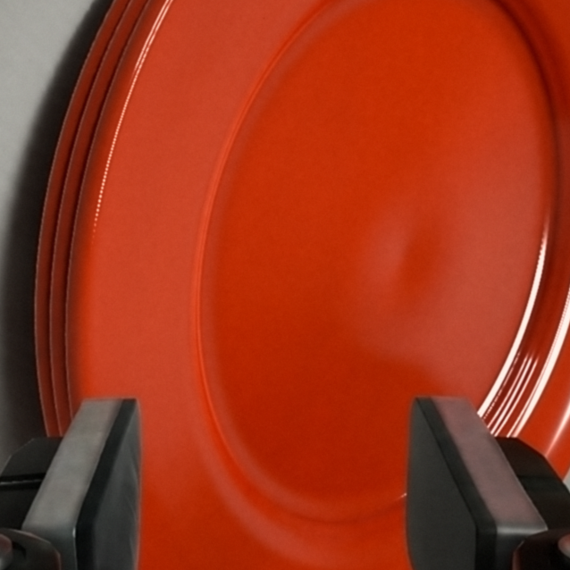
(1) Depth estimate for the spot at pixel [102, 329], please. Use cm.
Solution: 21.6cm
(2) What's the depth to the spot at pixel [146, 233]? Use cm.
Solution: 22.2cm
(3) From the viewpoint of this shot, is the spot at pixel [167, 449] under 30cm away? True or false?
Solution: true
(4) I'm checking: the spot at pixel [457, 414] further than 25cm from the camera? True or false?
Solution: false
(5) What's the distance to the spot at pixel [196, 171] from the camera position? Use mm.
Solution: 233mm
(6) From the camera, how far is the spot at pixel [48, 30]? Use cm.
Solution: 23.0cm
